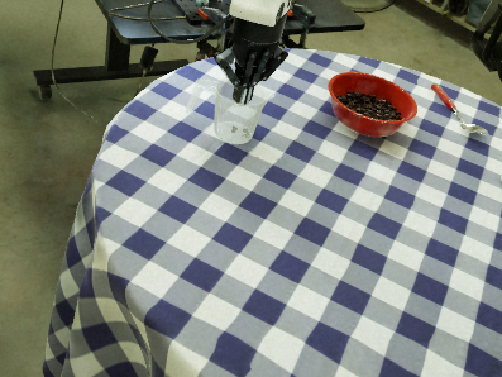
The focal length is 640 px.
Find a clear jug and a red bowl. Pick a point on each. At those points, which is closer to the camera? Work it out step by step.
Clear jug: at (237, 127), depth ~ 99.8 cm
Red bowl: at (361, 80), depth ~ 119.2 cm
Compare the depths: 99.8 < 119.2
Closer: clear jug
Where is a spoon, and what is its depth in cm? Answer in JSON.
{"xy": [435, 86], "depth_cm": 129.9}
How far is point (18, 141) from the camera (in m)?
2.076
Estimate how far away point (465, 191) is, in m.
1.046
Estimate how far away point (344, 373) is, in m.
0.719
